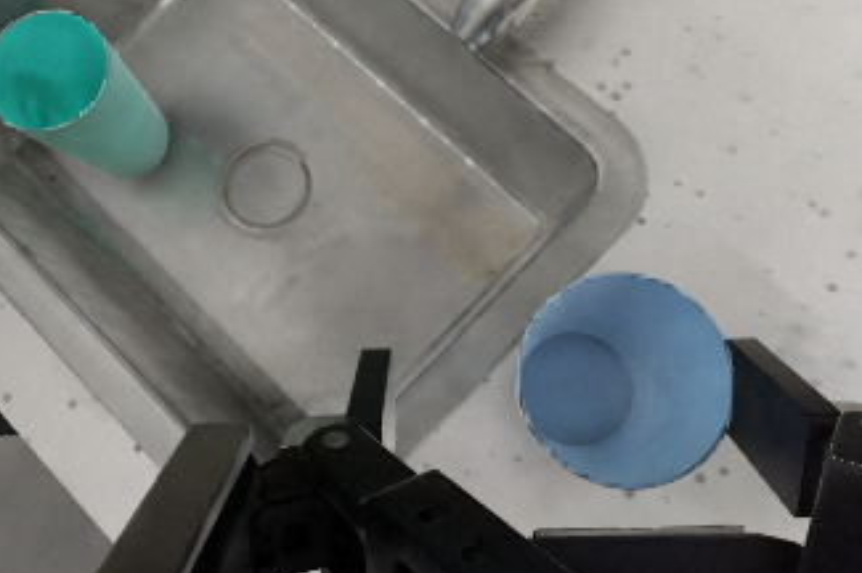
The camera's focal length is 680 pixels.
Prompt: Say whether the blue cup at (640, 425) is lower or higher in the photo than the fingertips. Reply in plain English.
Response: The blue cup at (640, 425) is lower in the photo.

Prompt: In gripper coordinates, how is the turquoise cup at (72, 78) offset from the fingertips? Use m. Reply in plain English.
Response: Approximately 0.180 m to the left, 0.058 m up and 0.146 m forward.

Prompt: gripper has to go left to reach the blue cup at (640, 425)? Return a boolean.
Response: False

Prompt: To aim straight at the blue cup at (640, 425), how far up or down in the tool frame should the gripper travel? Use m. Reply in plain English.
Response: Move 0.031 m down.

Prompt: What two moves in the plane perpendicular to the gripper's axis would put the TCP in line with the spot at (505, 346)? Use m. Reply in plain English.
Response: To center the spot at (505, 346) on the tool axis, the gripper moves 0.005 m to the left and 0.020 m down.

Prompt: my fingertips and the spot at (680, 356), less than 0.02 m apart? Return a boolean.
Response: False

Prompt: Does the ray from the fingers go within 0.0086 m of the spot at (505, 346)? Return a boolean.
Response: False

